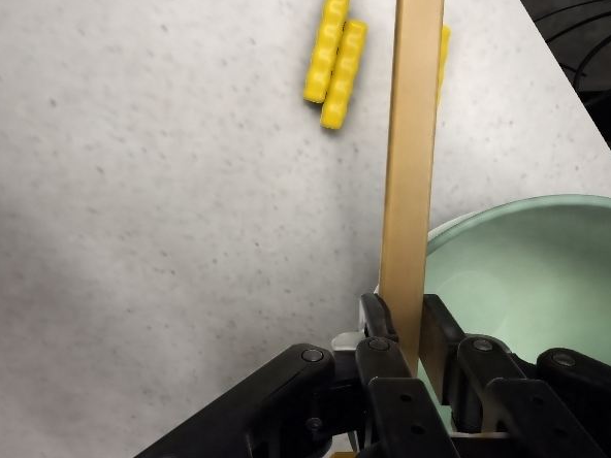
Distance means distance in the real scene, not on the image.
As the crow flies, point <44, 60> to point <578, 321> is 0.316 metres.
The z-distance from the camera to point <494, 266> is 0.263 metres.
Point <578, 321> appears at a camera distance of 0.256 metres.
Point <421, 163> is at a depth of 0.148 metres.
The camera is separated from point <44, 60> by 0.233 metres.
